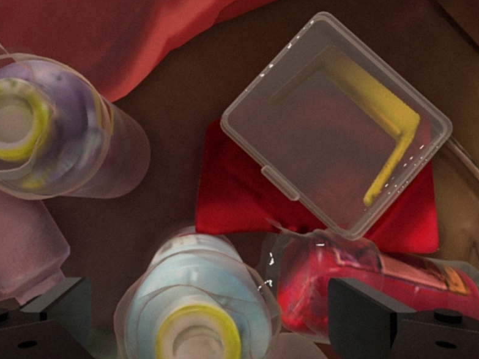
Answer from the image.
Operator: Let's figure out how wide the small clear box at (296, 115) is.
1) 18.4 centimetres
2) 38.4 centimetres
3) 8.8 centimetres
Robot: 3
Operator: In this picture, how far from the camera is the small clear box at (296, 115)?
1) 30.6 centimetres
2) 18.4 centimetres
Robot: 2
